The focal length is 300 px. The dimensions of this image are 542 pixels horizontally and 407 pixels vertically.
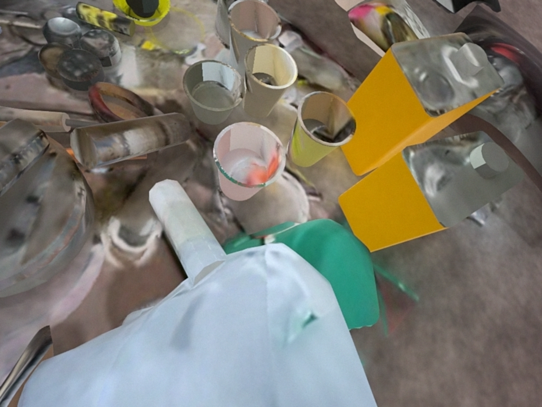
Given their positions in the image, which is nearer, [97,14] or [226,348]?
[226,348]

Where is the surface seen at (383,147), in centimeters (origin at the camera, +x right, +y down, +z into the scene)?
(16.6, -8.3, 44.6)

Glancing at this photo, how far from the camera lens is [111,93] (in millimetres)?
440

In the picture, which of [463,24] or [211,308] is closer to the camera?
[211,308]

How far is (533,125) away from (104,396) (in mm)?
685

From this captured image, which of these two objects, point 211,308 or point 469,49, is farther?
point 469,49

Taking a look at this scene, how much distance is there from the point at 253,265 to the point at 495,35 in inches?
29.96

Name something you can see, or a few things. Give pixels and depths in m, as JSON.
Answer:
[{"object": "brownish cylinder", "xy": [106, 149], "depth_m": 0.319}, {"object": "shiny brown curved scrap", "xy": [11, 390], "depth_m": 0.227}, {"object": "grey-green cup", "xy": [209, 100], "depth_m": 0.464}]

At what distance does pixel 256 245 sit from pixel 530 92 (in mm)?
545

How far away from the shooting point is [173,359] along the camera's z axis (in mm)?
244

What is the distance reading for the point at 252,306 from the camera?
10.54 inches

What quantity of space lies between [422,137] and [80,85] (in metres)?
0.521

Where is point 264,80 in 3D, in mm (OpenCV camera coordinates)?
(-10, -195, 481)

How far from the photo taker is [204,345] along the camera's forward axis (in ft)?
0.810

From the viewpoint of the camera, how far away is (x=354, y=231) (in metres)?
0.484

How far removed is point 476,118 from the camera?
0.510 meters

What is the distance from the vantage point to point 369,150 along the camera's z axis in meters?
0.474

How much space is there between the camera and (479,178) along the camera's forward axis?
369 millimetres
